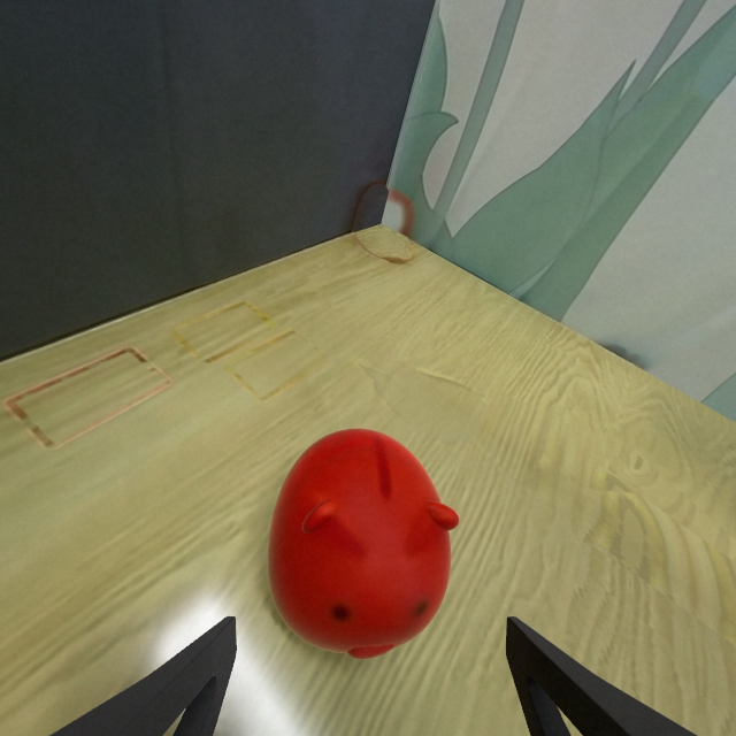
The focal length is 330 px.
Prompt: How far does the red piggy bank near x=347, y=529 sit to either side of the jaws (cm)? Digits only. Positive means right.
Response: -1

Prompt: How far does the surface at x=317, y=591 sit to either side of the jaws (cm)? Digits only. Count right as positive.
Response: -2

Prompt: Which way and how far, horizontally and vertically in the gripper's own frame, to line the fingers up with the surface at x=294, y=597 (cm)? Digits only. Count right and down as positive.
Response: [-3, 2]

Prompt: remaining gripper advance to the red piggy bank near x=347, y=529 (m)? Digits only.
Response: 0.04

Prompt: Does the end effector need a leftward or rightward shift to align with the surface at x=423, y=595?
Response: right

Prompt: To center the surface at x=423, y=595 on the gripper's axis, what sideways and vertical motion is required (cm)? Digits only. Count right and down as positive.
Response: [2, 2]

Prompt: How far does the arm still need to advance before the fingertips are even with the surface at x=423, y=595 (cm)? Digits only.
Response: 4

